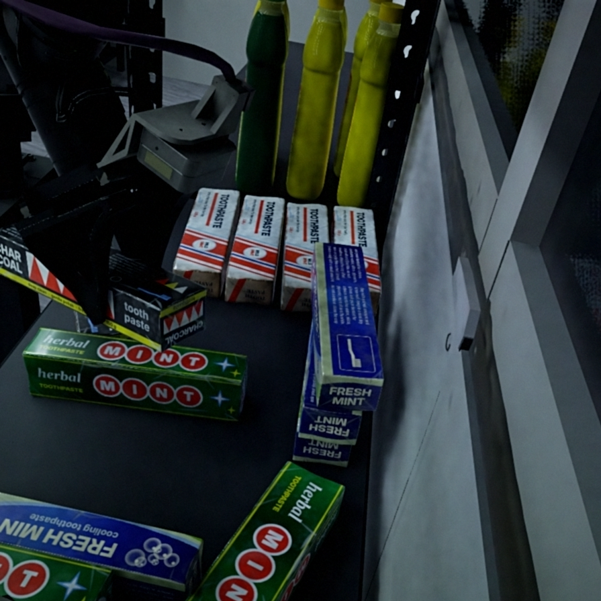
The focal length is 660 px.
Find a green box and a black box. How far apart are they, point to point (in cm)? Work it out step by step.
Green box: at (127, 361), depth ≈ 55.8 cm
Black box: at (133, 301), depth ≈ 45.9 cm
Difference across the image ≈ 5.8 cm
Depth difference = 55.8 - 45.9 = 9.9 cm
Total distance = √(difference across the image² + depth difference²) = √(5.8² + 9.9²) = 11.5 cm
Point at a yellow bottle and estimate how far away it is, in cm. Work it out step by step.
Position in the image: (327, 62)
Edge pixels: (300, 199), (331, 9)
Span in pixels = √((331 - 300)² + (199 - 9)²) = 193 px
Physical span ≈ 24.9 cm
Distance from the camera = focal length × physical span / span in pixels = 660 × 24.9 / 193 = 85.2 cm
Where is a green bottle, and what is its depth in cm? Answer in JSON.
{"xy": [263, 119], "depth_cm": 87.7}
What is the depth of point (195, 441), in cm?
56.5
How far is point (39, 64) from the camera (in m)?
0.39
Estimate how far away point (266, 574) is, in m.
0.44
